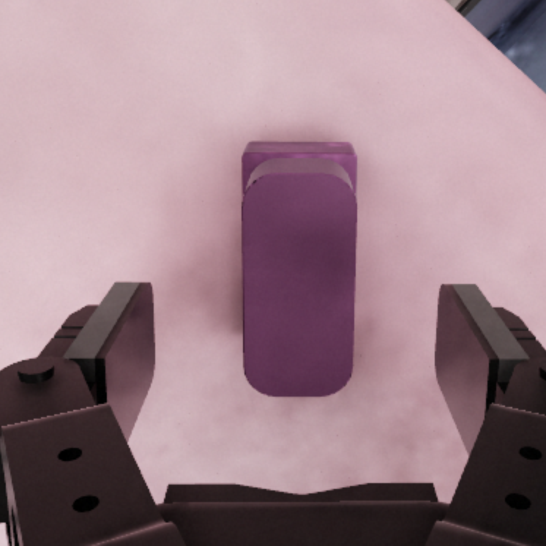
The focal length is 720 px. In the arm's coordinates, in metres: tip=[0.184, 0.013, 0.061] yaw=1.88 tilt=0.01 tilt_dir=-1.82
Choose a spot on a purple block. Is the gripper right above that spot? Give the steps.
Purple block: pixel (312, 275)
Going straight down, the gripper lands at: (297, 278)
Offset right in the picture ≈ 0.004 m
Offset up in the picture ≈ 0.001 m
Picture right, in the arm's axes = (cos(yaw), sin(yaw)) = (cos(1.88), sin(1.88)) = (-0.304, 0.953)
Picture up, in the arm's axes = (-sin(yaw), cos(yaw)) = (-0.953, -0.304)
Move = offset right × picture right + offset up × picture up = 0.004 × (-0.304, 0.953) + 0.001 × (-0.953, -0.304) = (-0.002, 0.004) m
Goal = tip + move = (0.184, 0.013) + (-0.002, 0.004) = (0.182, 0.017) m
Length of the move = √((-0.002)² + 0.004²) = 0.004 m
Lined up (within 0.02 m)? 0.004 < 0.02, so yes
